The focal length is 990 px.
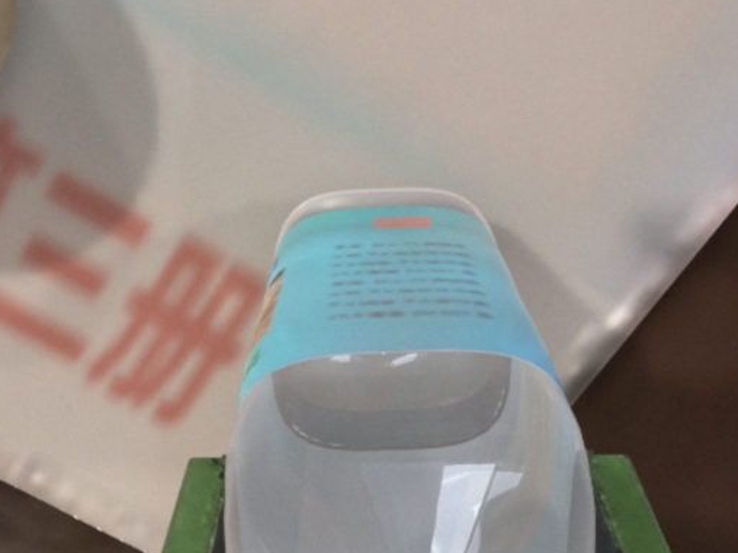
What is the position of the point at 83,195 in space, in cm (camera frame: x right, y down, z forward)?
(-7.7, -2.2, 26.7)

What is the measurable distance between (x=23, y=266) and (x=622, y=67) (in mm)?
170

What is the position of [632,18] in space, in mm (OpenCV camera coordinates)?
(67, -65, 251)

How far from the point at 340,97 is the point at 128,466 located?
12.8 cm

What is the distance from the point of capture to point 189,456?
29.6 centimetres

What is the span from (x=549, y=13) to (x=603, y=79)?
2.2cm

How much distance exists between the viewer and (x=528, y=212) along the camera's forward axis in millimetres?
269

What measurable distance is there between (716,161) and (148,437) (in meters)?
0.178

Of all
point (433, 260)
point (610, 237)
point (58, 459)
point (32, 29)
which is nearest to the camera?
point (433, 260)

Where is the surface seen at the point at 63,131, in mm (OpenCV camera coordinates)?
(-81, -38, 260)

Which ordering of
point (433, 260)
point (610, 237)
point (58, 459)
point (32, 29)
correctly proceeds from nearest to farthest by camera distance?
point (433, 260) → point (32, 29) → point (610, 237) → point (58, 459)

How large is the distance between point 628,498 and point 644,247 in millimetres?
142

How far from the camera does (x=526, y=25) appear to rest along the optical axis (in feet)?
0.826

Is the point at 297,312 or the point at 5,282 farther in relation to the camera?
the point at 5,282

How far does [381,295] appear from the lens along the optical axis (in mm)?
176

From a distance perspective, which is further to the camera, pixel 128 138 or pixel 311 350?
pixel 128 138

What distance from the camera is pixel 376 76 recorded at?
25.6 centimetres

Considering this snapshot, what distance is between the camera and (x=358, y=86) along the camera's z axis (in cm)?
25.7

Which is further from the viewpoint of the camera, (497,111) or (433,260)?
(497,111)

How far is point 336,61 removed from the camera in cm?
25.4

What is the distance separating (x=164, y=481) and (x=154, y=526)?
0.017 meters

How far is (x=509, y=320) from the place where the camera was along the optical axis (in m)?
0.169

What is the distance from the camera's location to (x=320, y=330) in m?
0.163
